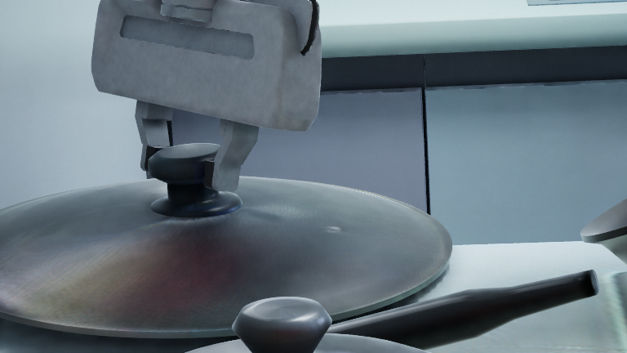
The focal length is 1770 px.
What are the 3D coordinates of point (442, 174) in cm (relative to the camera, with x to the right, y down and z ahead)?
(15.6, -0.2, 214.7)

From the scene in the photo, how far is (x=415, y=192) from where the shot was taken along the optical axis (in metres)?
2.15

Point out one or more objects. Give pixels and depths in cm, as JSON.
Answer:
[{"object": "dark pan", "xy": [478, 310], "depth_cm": 88.2}]

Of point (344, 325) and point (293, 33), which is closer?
point (344, 325)

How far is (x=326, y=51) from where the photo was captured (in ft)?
6.85

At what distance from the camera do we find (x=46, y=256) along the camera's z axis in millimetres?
1095

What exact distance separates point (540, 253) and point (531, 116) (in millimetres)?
975

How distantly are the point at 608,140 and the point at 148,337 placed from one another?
3.954 ft

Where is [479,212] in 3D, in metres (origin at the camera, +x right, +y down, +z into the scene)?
(0.202, 0.043, 2.155)

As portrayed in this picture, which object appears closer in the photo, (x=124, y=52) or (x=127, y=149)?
(x=124, y=52)

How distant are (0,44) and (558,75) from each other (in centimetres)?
86.2

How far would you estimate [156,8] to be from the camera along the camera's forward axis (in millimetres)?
1154

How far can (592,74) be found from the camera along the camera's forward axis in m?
2.12

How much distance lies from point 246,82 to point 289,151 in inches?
42.11

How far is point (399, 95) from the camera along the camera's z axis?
6.975ft

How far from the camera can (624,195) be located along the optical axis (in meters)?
2.13

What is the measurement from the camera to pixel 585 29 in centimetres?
205.5
